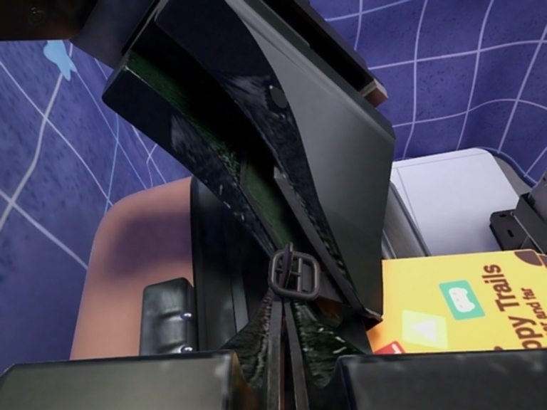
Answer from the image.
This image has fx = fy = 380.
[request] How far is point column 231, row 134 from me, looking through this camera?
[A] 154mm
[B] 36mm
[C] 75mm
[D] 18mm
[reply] [A]
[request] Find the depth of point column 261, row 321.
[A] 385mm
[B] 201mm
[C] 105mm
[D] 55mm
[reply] [C]
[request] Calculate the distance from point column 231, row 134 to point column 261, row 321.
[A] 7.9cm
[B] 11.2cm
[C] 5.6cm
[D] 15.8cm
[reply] [A]
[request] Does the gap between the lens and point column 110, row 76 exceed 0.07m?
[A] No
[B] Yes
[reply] [B]
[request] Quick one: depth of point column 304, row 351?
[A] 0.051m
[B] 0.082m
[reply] [B]
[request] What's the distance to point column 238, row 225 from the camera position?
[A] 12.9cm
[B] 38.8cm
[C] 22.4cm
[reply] [C]
